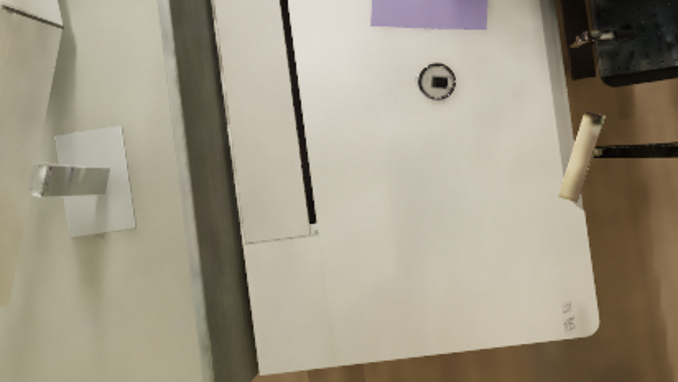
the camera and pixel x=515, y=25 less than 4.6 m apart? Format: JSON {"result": true}
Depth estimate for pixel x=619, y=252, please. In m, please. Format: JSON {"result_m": 3.17}
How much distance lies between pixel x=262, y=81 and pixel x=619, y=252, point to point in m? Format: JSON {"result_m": 1.25}
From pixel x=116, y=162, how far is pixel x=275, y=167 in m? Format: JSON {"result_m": 0.37}
